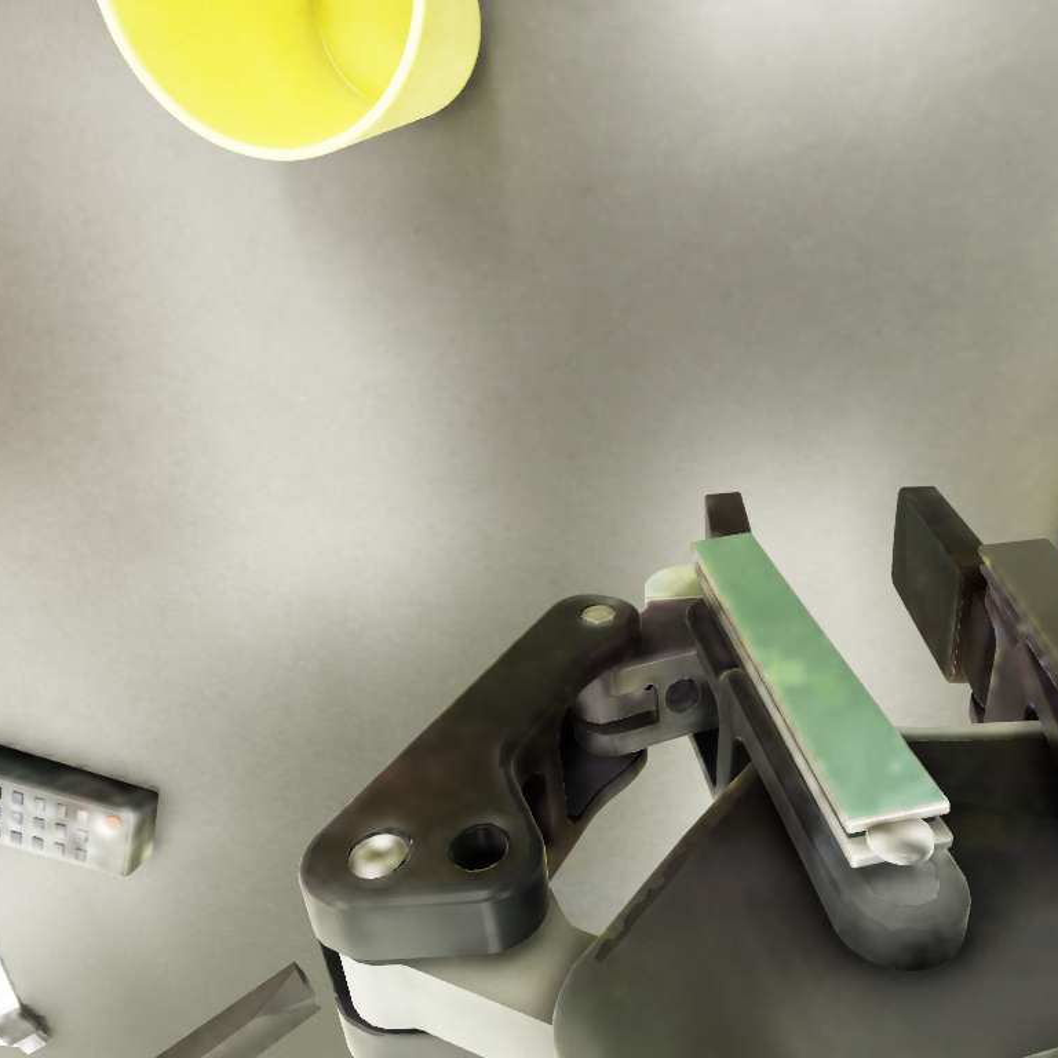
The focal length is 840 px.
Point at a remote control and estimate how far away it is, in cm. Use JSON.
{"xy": [120, 831], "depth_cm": 39.4}
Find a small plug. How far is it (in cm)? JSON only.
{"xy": [18, 1028], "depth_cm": 48.2}
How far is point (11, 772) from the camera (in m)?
0.390
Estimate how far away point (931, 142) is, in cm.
26.0
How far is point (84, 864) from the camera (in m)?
0.403
